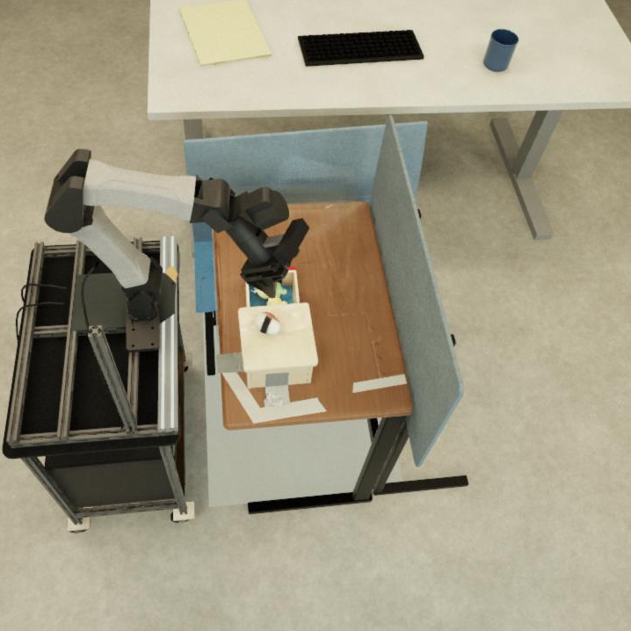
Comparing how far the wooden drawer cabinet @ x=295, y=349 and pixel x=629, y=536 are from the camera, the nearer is the wooden drawer cabinet @ x=295, y=349.
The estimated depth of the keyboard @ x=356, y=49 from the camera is 1.95 m.
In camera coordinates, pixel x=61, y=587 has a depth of 1.80 m.
